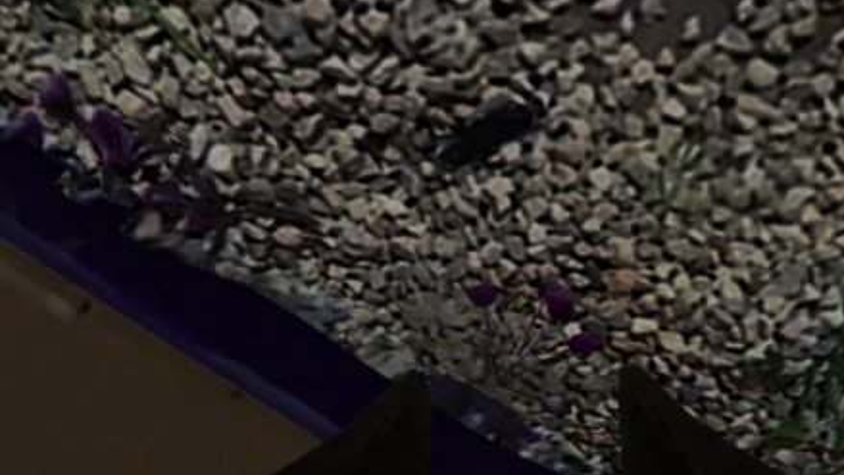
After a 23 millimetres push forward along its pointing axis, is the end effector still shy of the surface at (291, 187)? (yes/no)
yes
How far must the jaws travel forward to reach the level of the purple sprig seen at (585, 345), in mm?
19 millimetres
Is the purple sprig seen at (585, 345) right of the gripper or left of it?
right
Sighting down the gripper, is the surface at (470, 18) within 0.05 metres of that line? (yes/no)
yes
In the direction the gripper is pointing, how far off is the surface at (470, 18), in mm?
43 millimetres
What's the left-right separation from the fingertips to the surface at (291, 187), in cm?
4.5 centimetres left
